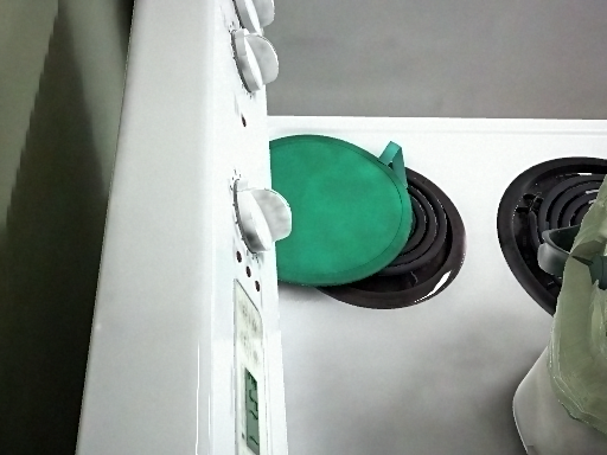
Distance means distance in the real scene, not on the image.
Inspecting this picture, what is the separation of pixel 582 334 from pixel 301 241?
30.1 cm

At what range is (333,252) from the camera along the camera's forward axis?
2.092ft

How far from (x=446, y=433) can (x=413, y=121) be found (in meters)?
0.366

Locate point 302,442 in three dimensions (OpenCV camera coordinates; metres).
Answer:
(0.000, 0.173, 0.546)

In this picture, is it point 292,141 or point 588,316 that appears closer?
point 588,316

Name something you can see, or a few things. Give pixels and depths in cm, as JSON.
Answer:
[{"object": "stove knob", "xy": [259, 204], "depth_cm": 43.4}]

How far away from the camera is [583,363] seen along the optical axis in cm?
39.3

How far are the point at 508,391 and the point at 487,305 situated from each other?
0.087 meters

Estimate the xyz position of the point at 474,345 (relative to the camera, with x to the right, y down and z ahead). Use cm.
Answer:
(15.5, 10.6, 61.4)

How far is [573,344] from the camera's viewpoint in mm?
399

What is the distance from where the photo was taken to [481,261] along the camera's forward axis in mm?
674

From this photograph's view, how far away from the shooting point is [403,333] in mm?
616

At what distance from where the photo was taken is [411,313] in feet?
2.066

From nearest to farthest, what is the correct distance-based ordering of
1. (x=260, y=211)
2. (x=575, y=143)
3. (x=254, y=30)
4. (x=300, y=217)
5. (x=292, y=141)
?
(x=260, y=211) < (x=254, y=30) < (x=300, y=217) < (x=292, y=141) < (x=575, y=143)

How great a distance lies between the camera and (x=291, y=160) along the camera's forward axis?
2.328 ft

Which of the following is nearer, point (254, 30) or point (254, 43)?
point (254, 43)

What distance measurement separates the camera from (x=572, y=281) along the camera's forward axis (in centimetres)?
42.1

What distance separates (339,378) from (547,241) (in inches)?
8.40
